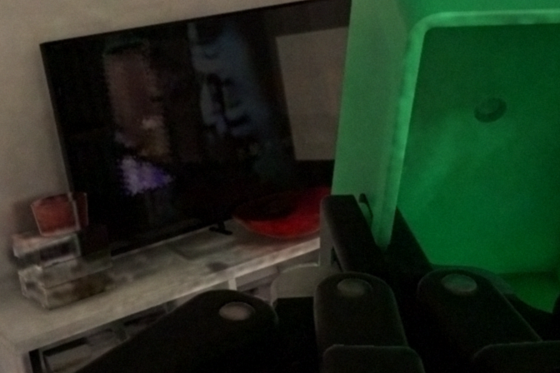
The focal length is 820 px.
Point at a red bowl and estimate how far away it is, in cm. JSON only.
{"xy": [280, 223], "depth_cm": 209.3}
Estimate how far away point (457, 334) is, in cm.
10.9
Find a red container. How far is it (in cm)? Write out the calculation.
Position in the image: (47, 211)
Opposite edges: (36, 219), (87, 209)
Size in the image = sqrt((87 - 36)^2 + (219 - 209)^2) = 52 px
Real size ≈ 12.4 cm
Depth = focal length * real size / size in the image = 820 * 12.4 / 52 = 195.5 cm
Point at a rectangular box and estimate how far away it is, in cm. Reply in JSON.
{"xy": [32, 272], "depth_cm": 197.0}
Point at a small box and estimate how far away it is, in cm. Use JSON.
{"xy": [32, 239], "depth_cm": 196.8}
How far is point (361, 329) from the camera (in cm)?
11.0
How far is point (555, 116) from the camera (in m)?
0.198
